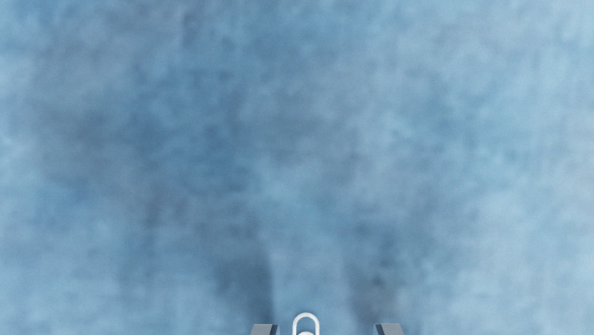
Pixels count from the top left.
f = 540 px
delta depth the spot at pixel <296, 321> vs the spot at pixel <261, 331> in inches? No need to be exact. Format: JSON -> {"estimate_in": 1}
Compute the depth of the spot at pixel <272, 325> in camera coordinates. Give it in inches. No need to be exact. Format: JSON -> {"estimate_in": 6}
Say the depth of the spot at pixel <259, 327>. Give it in inches. No need to be exact. Format: JSON -> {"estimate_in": 6}
Where along the depth axis is the spot at pixel <276, 332>, counting from the camera in inches? No need to be exact. Format: JSON -> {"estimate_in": 6}
How far would I have to move to get from the spot at pixel <261, 331> to the spot at pixel <296, 321> in a straight line in inches? No need to be exact. Format: JSON -> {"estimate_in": 1}
Camera-to-spot at pixel <394, 327> range in inches? No need to be exact. Format: JSON -> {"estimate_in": 6}
Tell me how far into the scene the spot at pixel <396, 327> sits, measured from the camera. Give it in inches. No need to be exact. Format: JSON -> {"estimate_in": 6}
